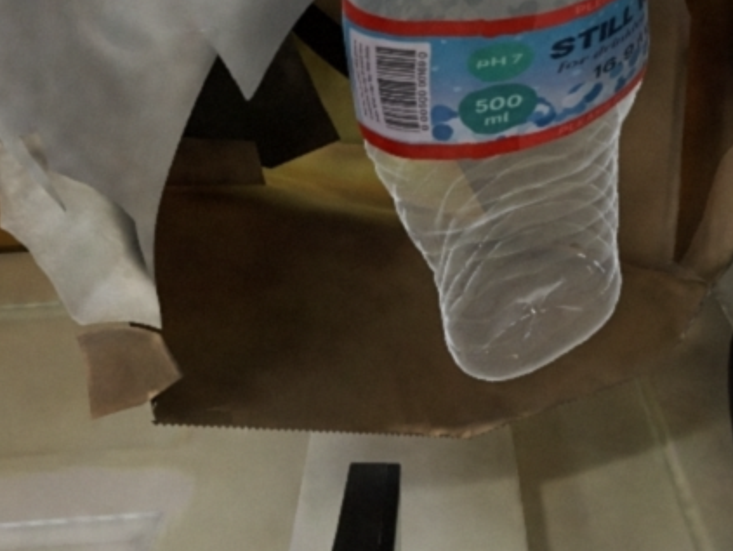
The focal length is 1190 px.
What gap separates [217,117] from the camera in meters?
0.413

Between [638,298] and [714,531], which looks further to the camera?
[714,531]

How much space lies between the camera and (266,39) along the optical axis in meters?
0.335

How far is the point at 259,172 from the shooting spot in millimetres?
417

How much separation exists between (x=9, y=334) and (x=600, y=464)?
668mm

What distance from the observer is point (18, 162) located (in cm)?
26.6

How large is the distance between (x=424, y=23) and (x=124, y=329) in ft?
0.334

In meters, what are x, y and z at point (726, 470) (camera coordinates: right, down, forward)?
(0.152, 0.082, 0.491)

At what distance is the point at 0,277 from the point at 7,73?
0.930 meters

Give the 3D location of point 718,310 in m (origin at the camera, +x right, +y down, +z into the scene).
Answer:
(0.194, 0.019, 0.647)

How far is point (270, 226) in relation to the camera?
409mm

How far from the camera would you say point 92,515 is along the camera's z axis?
0.730 m

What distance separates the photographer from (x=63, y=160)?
0.274 m

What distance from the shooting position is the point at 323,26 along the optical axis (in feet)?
1.368

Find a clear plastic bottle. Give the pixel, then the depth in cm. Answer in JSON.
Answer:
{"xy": [554, 0], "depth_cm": 27.9}

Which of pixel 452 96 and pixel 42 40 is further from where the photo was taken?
pixel 452 96

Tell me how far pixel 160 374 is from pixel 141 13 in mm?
90

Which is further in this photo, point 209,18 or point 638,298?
point 638,298
